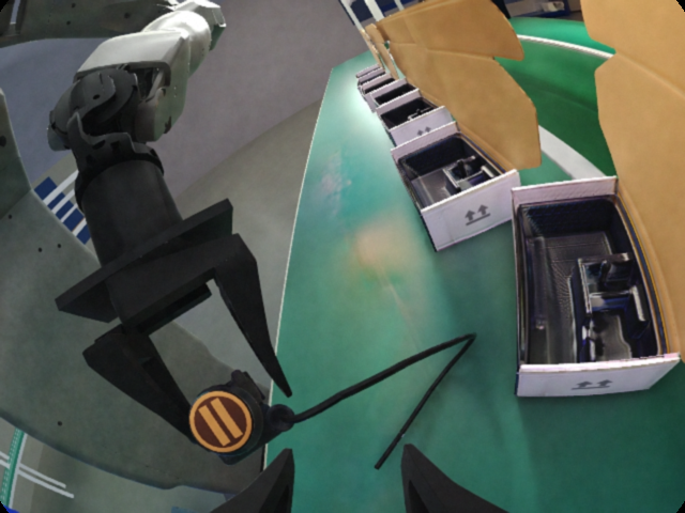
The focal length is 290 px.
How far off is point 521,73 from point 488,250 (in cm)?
61.1

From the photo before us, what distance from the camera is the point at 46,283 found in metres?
0.156

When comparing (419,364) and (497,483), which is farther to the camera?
(419,364)

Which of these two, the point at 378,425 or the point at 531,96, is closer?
the point at 378,425

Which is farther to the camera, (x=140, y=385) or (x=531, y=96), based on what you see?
(x=531, y=96)

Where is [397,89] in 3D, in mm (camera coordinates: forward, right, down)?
(699, 152, -461)

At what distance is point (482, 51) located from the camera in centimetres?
18.5

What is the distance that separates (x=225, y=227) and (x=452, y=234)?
0.235m

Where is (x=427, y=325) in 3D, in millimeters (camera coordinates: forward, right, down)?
(260, 80, 65)

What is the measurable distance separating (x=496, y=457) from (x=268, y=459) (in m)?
0.211

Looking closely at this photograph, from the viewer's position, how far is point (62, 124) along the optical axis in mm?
105

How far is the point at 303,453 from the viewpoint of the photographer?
22.6 cm

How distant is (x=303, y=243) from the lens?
1.536ft

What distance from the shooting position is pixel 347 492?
183mm

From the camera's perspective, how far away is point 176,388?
0.133 meters

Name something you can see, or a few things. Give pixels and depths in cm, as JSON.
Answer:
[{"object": "black cord", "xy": [349, 392], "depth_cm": 12.1}, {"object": "short cylinder", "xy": [215, 414], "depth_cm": 10.3}, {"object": "open box", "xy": [487, 122], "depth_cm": 26.2}]

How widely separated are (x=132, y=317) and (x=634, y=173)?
0.332 m

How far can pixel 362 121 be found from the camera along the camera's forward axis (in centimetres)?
75.8
